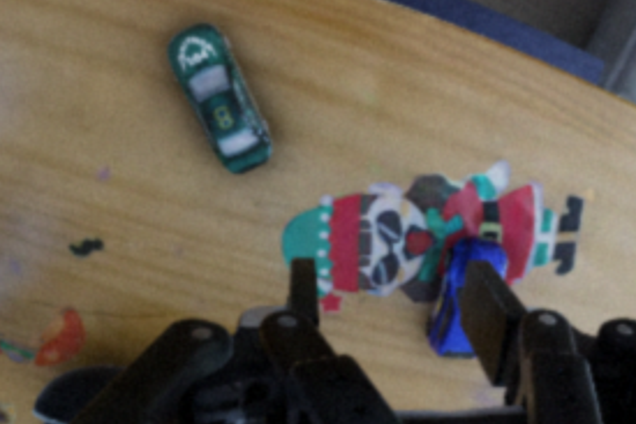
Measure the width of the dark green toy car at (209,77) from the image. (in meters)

0.025 m or so.

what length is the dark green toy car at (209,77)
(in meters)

I make the dark green toy car at (209,77) about 0.073 m.

